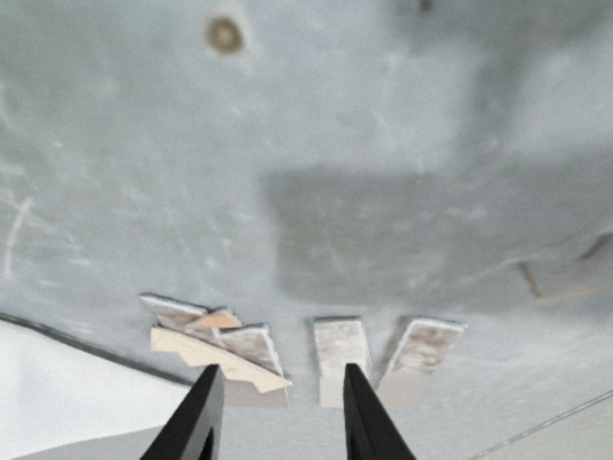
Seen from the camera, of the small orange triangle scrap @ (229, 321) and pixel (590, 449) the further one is pixel (590, 449).
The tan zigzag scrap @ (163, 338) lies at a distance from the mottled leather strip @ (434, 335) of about 0.131 m.
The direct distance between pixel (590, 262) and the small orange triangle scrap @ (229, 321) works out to 0.144 m.
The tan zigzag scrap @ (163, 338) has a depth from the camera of 0.190 m.
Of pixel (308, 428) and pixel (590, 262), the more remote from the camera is pixel (308, 428).
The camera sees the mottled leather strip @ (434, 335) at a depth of 0.174 m.
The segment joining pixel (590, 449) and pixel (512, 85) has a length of 0.310 m.
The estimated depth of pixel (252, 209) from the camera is 0.127 m.
